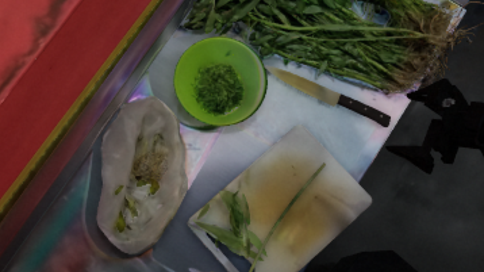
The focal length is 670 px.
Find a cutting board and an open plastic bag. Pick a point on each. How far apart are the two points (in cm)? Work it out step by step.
Cutting board: at (279, 169), depth ≈ 130.4 cm
Open plastic bag: at (127, 200), depth ≈ 127.9 cm
Offset across the image ≈ 30.1 cm
Depth offset = 130.4 - 127.9 = 2.5 cm
Distance = √(offset across the image² + depth offset²) = √(30.1² + 2.5²) = 30.2 cm
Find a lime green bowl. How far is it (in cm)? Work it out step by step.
Position in the image: (245, 64)
Opposite edges: (173, 81), (267, 81)
Size in the image = 267 - 173 = 94 px
Physical size ≈ 18.3 cm
Depth = focal length · physical size / size in the image = 670 · 18.3 / 94 = 130.4 cm
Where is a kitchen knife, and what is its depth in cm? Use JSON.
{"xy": [302, 81], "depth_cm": 134.2}
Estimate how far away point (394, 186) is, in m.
2.181
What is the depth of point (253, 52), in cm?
130.4
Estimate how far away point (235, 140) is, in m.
1.324
